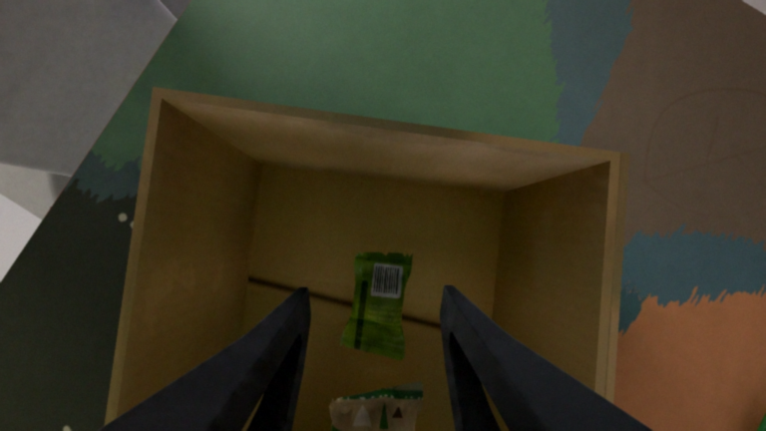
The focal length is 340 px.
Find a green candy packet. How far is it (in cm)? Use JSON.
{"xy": [371, 325], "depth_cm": 18.4}
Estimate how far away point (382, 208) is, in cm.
19.5
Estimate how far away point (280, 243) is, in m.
0.193
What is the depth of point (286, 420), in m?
0.091
